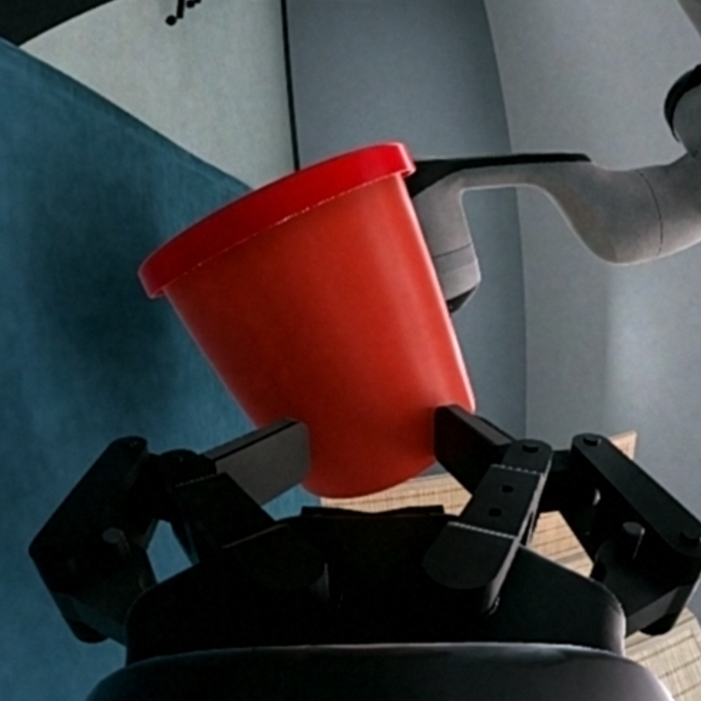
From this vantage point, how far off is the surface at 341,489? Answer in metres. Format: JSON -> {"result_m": 0.152}
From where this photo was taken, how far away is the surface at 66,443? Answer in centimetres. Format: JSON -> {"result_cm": 13.5}
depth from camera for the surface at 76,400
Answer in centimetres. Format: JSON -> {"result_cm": 14.5}
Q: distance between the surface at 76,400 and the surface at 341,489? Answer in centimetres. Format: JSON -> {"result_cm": 11.3}
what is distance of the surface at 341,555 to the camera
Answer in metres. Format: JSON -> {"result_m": 0.071}
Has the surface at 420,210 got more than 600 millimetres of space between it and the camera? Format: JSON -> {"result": false}
